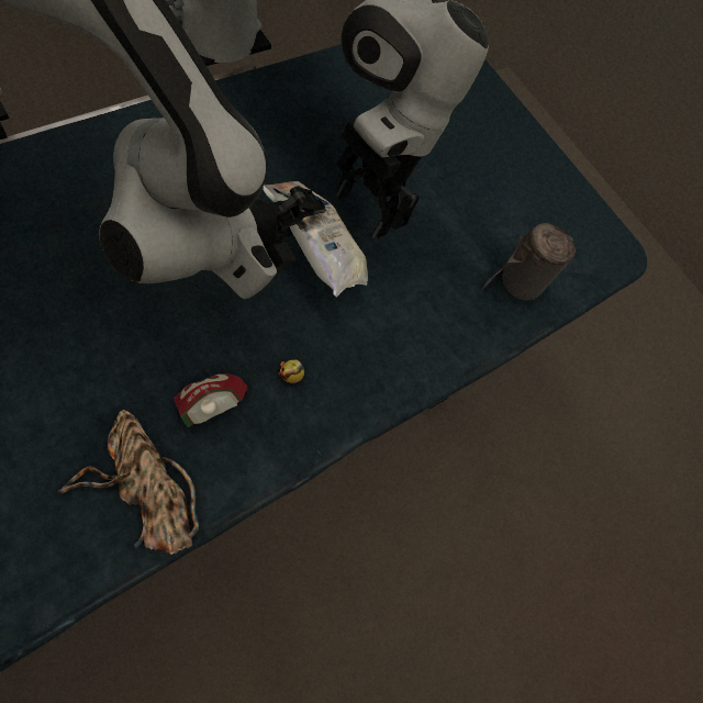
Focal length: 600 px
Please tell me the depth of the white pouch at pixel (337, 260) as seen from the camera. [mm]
882 millimetres

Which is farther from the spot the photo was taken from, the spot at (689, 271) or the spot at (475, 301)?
The spot at (689, 271)

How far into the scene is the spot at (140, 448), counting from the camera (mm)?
792 millimetres

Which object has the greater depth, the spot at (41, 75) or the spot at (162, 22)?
The spot at (41, 75)

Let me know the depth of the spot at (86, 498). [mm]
788 millimetres

